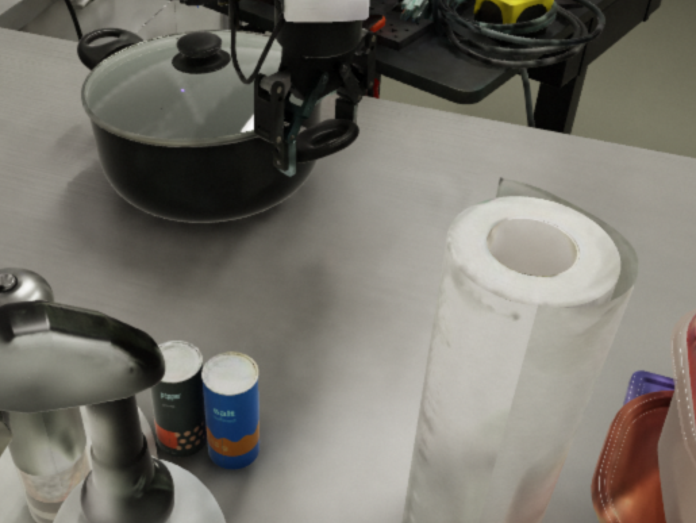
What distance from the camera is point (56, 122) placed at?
0.996m

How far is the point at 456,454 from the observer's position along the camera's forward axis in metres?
0.480

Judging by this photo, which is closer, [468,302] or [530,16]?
[468,302]

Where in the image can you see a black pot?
(138,177)

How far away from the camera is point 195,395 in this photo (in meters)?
0.609

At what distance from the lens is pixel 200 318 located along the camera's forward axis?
29.99 inches

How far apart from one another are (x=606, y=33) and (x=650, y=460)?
1206 millimetres

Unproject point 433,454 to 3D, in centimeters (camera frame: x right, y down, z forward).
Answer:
(4.9, 11.3, 49.8)

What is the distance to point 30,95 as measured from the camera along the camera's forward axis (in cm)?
104.1

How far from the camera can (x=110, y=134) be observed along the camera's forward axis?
0.794m

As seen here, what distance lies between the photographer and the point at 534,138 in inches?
40.27

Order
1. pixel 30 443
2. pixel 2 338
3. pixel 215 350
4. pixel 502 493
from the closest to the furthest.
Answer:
pixel 2 338
pixel 502 493
pixel 30 443
pixel 215 350

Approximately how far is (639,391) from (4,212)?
2.073ft

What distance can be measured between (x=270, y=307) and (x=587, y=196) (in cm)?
38.5

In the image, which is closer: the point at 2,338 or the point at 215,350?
the point at 2,338

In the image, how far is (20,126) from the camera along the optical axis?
38.81 inches

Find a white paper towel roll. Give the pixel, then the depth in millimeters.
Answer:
(489, 384), 435 millimeters

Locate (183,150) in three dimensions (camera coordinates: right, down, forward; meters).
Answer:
(-0.152, -0.102, 0.772)

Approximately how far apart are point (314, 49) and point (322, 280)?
0.744 ft
